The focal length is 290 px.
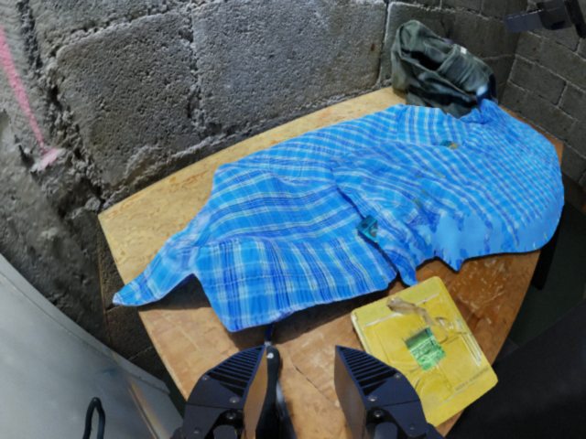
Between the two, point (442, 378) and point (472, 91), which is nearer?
point (442, 378)

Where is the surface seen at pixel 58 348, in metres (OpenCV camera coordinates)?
(-0.345, 0.190, 0.299)

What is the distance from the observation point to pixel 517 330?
77.4cm

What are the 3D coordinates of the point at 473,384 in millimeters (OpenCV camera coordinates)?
(154, 140, 186)

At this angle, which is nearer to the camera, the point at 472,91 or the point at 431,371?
the point at 431,371

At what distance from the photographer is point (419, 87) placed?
1.635ft

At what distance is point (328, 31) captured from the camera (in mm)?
422

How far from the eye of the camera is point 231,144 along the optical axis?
0.444m

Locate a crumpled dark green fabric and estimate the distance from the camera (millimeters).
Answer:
(437,63), 464 millimeters

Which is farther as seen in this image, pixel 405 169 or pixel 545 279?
pixel 545 279

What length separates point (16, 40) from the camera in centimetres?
15.6

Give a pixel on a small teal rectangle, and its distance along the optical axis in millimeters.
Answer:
[369, 228], 284 millimeters

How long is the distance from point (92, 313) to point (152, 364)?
307mm

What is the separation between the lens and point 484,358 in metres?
0.200

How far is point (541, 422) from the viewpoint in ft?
0.660

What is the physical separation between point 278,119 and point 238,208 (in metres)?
0.260

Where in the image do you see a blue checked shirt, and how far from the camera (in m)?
(499,202), 0.305 m

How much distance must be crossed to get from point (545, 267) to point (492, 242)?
3.544 feet

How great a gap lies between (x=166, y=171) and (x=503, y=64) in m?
1.891

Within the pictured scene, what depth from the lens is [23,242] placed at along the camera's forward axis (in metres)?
0.275
